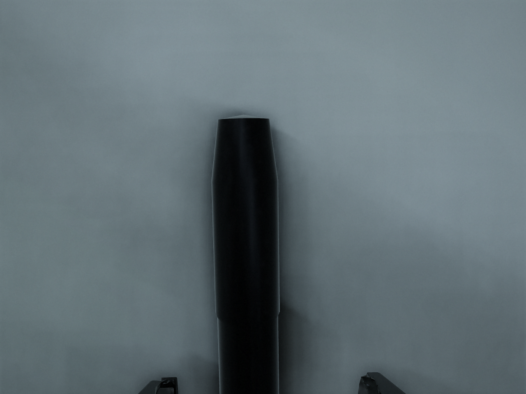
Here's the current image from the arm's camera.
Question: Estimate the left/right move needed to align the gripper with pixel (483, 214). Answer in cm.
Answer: It comes to 5.0 centimeters right.

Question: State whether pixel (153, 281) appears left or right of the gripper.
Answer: Left.

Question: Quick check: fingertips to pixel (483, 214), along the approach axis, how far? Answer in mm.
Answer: 25 millimeters along the approach axis.

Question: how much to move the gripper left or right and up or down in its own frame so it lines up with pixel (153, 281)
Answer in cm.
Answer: Move 2.5 centimeters left and 1.5 centimeters up.

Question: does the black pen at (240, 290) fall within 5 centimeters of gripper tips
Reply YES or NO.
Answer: YES

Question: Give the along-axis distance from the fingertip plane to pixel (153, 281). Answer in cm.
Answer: Still 2.1 centimeters.

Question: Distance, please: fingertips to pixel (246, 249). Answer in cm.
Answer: Around 3.1 centimeters to pixel (246, 249).

